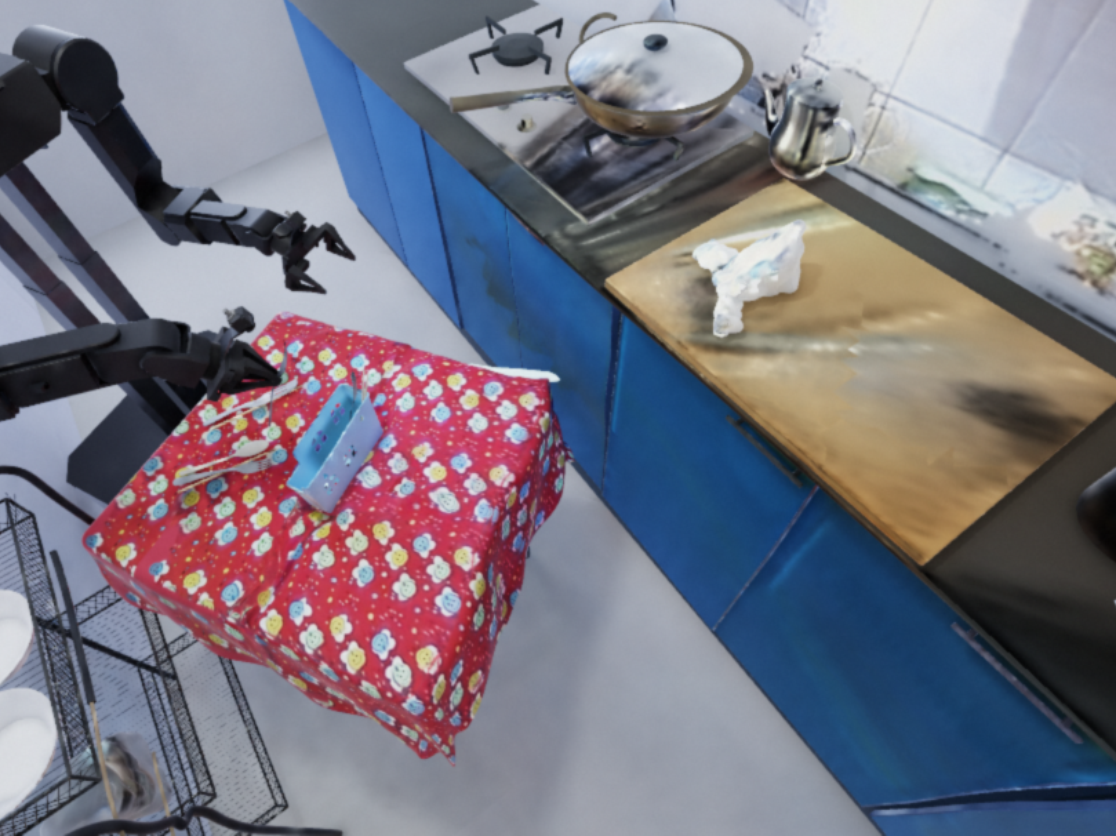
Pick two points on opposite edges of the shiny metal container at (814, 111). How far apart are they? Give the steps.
True span: about 16.9 cm
Edge pixels: (792, 81), (821, 173)
Apparent span = sqrt((821 - 792)^2 + (173 - 81)^2) = 96 px
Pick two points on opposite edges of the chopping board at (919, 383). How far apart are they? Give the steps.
True span: about 59.2 cm
Edge pixels: (724, 211), (1026, 477)
Apparent span = sqrt((1026 - 724)^2 + (477 - 211)^2) = 402 px
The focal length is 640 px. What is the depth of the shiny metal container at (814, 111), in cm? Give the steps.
Depth = focal length * true span / apparent span = 640 * 16.9 / 96 = 112.7 cm
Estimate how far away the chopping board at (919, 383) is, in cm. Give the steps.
Depth = focal length * true span / apparent span = 640 * 59.2 / 402 = 94.2 cm
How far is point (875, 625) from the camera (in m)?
0.97
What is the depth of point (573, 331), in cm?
138.6
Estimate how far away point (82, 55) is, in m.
1.08
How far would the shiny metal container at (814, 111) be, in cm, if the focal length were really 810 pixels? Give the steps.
Depth = focal length * true span / apparent span = 810 * 16.9 / 96 = 142.6 cm
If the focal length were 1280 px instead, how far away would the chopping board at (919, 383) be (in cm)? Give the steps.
Depth = focal length * true span / apparent span = 1280 * 59.2 / 402 = 188.5 cm
